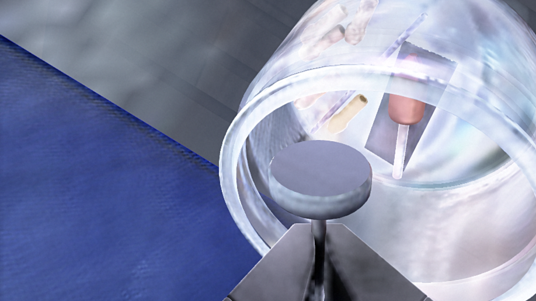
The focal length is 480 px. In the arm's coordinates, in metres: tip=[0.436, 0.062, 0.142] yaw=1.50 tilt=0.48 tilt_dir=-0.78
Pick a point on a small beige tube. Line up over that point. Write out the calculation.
Small beige tube: pixel (356, 105)
Spot straight below the gripper: (367, 107)
Error right in the image ~ -0.002 m
Error up in the image ~ 0.004 m
Image right, in the arm's axes = (cos(yaw), sin(yaw)) = (cos(1.50), sin(1.50)) = (0.071, 0.997)
Image up, in the arm's axes = (-sin(yaw), cos(yaw)) = (-0.997, 0.071)
Move = error right * image right + error up * image up = -0.002 * (0.071, 0.997) + 0.004 * (-0.997, 0.071) = (-0.004, -0.002) m
Goal = tip + move = (0.436, 0.062) + (-0.004, -0.002) = (0.432, 0.060) m
Length of the move = sqrt((-0.004)**2 + (-0.002)**2) = 0.004 m
Lined up before moving (within 0.02 m)? 0.004 < 0.02, so yes
